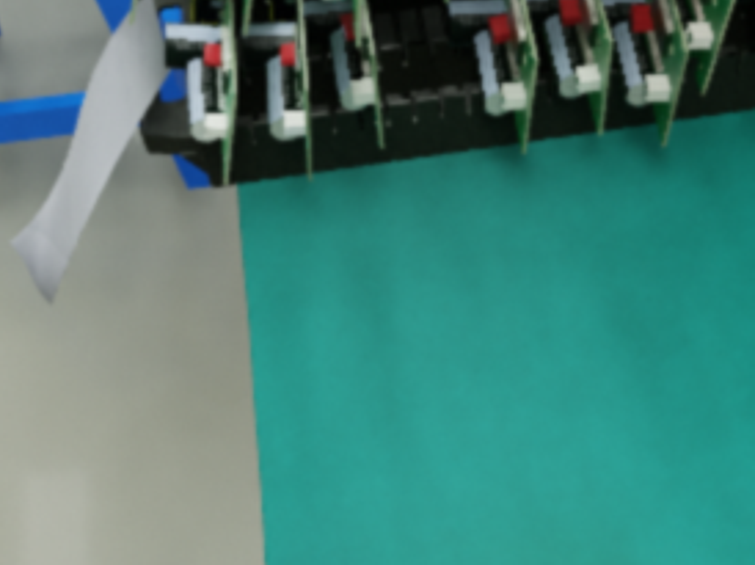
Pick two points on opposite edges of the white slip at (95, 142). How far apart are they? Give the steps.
True size ≈ 13.7 cm
Edges: (30, 274), (157, 19)
Apparent size = √((157 - 30)² + (274 - 19)²) = 285 px
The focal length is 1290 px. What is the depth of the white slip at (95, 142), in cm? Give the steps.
Depth = focal length × true size / apparent size = 1290 × 13.7 / 285 = 62.0 cm
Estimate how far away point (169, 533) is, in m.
1.32
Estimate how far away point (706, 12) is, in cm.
58.7
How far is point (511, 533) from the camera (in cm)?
51.9
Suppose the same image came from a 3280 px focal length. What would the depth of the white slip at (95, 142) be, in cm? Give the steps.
Depth = focal length × true size / apparent size = 3280 × 13.7 / 285 = 157.7 cm
